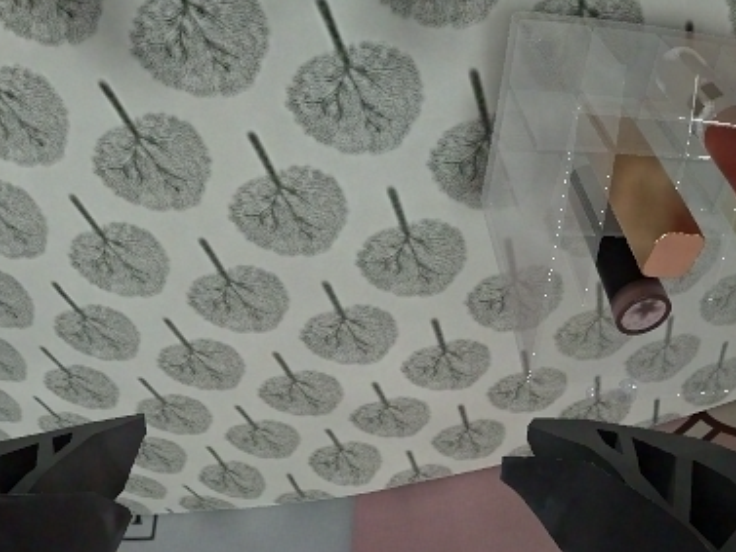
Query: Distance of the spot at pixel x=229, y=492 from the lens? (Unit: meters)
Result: 0.449 m, roughly.
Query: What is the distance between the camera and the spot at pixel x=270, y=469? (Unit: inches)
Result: Roughly 16.9 in.
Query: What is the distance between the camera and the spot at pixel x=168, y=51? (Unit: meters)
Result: Somewhere near 0.206 m.
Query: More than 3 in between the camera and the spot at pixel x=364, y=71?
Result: Yes.
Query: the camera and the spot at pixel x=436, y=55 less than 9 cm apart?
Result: No.
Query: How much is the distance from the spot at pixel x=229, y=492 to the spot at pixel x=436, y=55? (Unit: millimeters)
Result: approx 364 mm
